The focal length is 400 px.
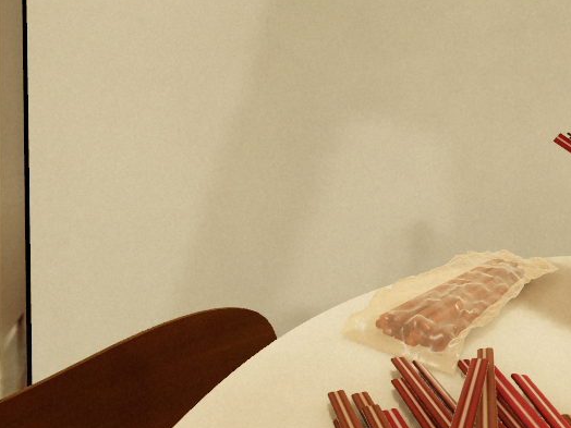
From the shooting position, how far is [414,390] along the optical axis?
14.2cm

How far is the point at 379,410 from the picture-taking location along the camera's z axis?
137 mm

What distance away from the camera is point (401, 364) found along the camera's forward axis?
16.0cm

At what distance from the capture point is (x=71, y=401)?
37.7cm

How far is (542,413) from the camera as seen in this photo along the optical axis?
0.397 feet

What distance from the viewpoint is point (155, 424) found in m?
0.42

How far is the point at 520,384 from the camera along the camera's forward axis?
0.14 m

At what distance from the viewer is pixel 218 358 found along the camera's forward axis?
45.7cm

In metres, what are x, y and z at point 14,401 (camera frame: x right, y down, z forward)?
(-0.190, 0.126, 0.349)

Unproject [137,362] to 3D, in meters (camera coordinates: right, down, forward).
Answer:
(-0.126, 0.124, 0.415)

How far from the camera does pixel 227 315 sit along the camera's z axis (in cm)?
46.6

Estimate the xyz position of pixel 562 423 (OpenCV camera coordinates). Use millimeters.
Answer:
(80, 57, 117)
